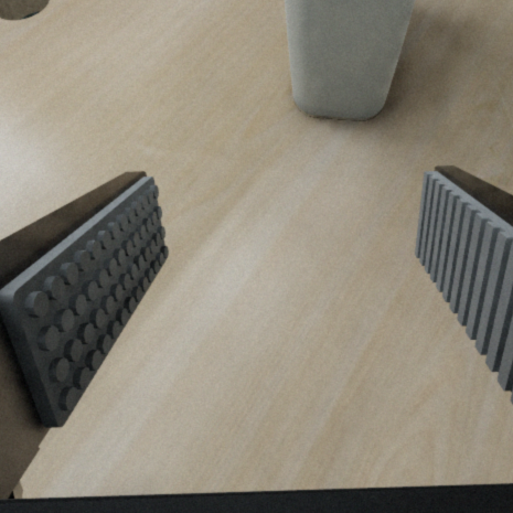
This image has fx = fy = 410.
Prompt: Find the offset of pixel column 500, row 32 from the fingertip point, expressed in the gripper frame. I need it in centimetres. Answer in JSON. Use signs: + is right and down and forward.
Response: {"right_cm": 17.6, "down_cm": -5.7, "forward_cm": 28.0}

